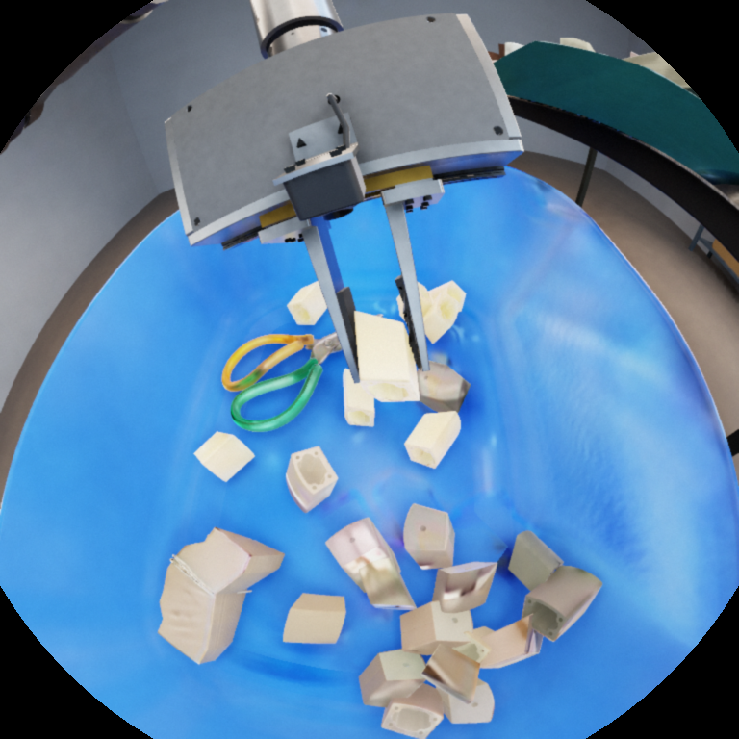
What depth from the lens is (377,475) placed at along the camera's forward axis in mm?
240

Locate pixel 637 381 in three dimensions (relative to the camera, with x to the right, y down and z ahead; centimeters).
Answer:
(17.3, 0.8, 13.5)

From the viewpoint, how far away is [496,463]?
0.235 metres

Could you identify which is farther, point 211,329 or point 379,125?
point 211,329

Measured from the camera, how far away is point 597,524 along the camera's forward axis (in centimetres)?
13.7

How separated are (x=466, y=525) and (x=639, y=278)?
0.230 metres

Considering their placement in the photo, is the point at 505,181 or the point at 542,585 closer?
the point at 542,585

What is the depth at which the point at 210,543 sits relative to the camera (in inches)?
6.75

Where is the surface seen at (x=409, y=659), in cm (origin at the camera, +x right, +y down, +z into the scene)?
(2.8, 20.4, 13.4)

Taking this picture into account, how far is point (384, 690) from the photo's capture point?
0.109 metres

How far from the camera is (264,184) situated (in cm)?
10.7

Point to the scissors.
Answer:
[325,343]

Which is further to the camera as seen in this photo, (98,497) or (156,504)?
(156,504)

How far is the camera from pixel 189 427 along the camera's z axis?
0.260 metres

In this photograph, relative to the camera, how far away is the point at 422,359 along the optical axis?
14.5 cm

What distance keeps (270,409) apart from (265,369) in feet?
0.140

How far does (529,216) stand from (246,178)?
27.8 cm

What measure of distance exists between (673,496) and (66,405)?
414 mm
